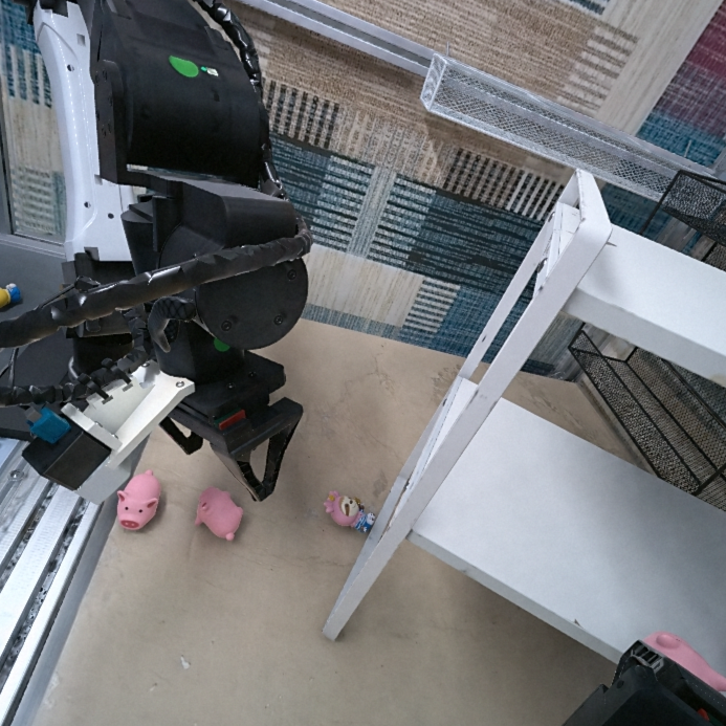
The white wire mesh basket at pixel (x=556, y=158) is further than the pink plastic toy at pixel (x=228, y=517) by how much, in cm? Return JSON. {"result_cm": 22.5}
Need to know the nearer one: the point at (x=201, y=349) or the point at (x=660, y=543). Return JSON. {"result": "point at (x=201, y=349)"}
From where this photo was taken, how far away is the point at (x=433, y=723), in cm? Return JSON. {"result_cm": 34.6}
